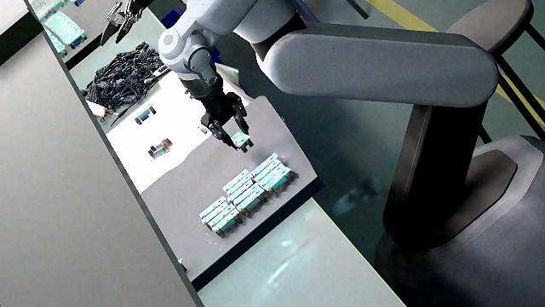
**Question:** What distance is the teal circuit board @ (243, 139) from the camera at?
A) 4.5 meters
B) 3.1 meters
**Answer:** A

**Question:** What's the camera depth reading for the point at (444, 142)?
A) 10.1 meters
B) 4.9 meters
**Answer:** B

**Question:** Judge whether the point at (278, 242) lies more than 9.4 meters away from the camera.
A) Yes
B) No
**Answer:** B

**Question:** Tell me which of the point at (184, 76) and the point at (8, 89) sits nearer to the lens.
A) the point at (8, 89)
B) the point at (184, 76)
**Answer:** A

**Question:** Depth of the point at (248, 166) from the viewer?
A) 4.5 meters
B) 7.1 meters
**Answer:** A

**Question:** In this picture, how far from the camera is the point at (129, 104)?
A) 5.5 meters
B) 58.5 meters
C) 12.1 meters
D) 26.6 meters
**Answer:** A

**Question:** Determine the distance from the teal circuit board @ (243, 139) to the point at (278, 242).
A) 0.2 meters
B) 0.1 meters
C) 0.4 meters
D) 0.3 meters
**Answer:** C

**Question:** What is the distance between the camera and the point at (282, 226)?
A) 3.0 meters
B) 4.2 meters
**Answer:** B

